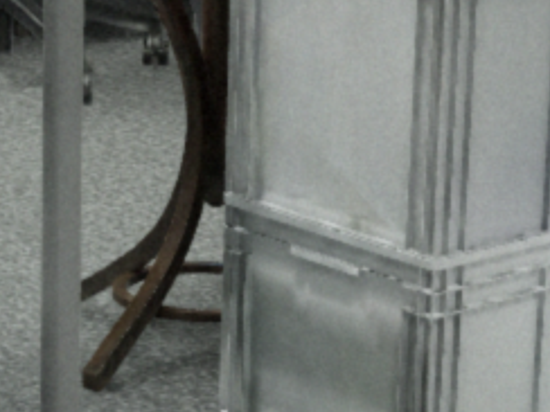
Distance of the grey container at 336,120 relative to the crate at 451,370? 0.35 m
Measure how far the surface at 203,100 and the brown coat rack at 165,239 are from each other. 0.21 m
i need the depth for the grey container at 336,120 3.72 m
Which is closer to where the photo was taken from, the surface at 48,311 or the brown coat rack at 165,239? the surface at 48,311
camera to the crate at 451,370 distance pls 3.71 m
